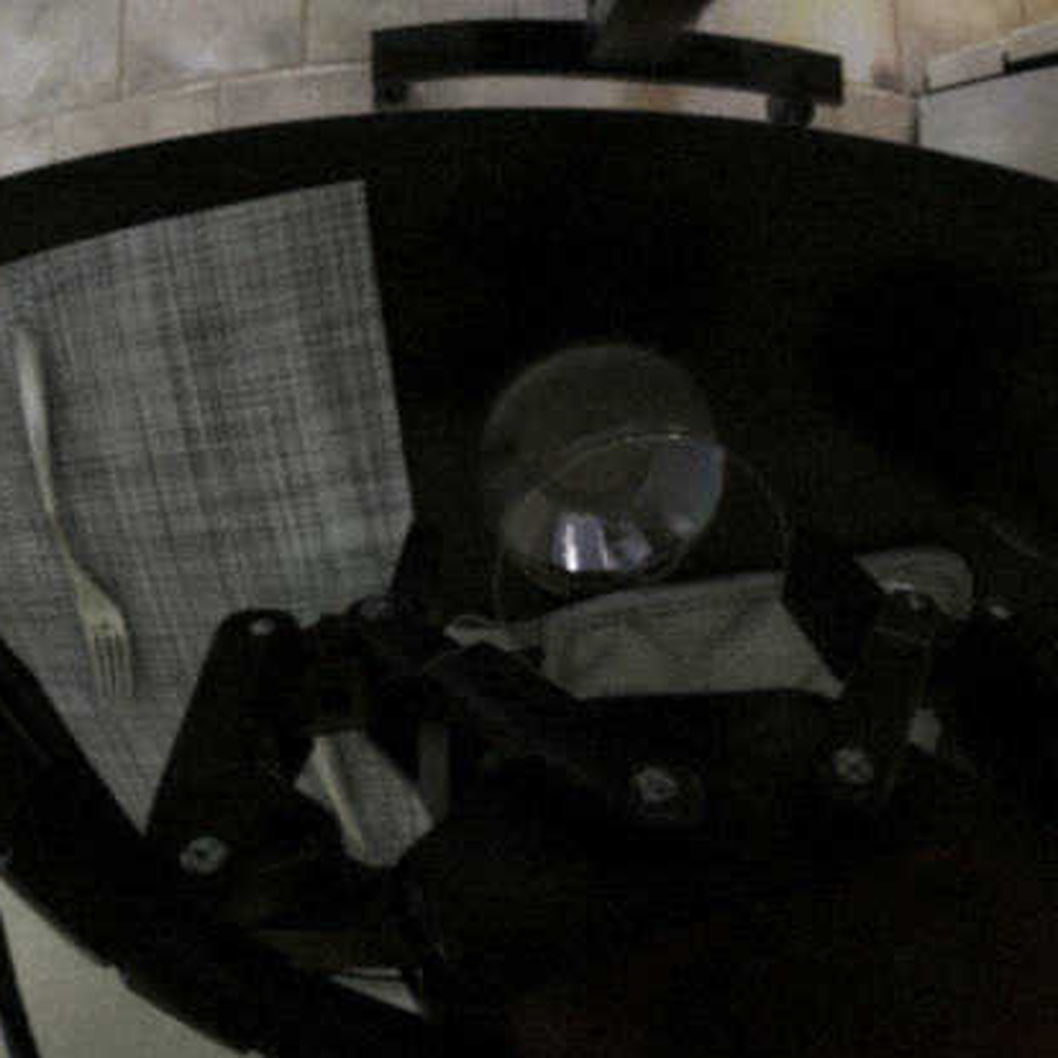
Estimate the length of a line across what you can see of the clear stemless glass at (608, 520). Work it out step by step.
True size ≈ 6.4 cm
Opposite edges: (481, 563), (760, 470)
Size in the image = √((760 − 481)² + (563 − 470)²) = 294 px
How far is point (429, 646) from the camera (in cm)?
10.1
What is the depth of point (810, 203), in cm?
21.3
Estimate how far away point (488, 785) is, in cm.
7.9
